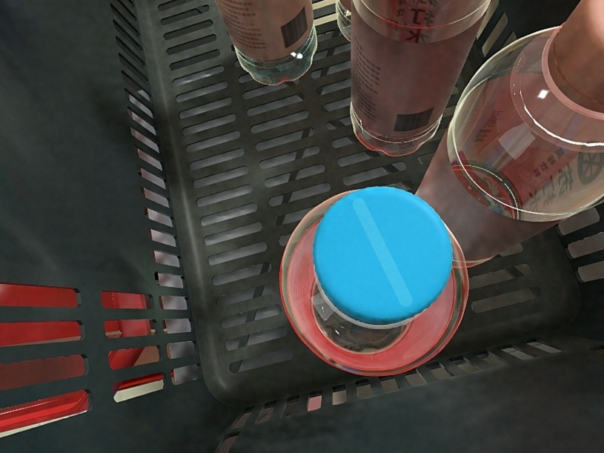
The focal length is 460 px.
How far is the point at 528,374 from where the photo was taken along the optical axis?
215mm

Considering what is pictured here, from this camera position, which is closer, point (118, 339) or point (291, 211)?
point (118, 339)

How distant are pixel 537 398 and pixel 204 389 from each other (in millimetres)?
184

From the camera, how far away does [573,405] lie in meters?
0.170

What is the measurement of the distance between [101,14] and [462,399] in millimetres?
309

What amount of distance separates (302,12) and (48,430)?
251 millimetres

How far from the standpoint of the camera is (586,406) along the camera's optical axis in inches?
6.57

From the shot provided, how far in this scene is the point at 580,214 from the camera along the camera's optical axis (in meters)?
0.385

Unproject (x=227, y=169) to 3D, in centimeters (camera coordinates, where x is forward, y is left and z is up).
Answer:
(33.3, 5.5, 4.2)

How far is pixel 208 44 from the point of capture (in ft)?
1.172

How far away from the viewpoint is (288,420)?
0.236 meters

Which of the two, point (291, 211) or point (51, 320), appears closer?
point (51, 320)

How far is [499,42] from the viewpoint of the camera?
29.3cm

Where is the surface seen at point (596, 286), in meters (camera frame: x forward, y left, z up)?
(0.267, -0.162, -0.033)

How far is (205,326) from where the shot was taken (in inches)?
12.10

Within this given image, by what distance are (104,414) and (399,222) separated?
0.162 m

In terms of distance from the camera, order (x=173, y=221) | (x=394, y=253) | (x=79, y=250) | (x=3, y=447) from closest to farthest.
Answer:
(x=394, y=253)
(x=3, y=447)
(x=79, y=250)
(x=173, y=221)
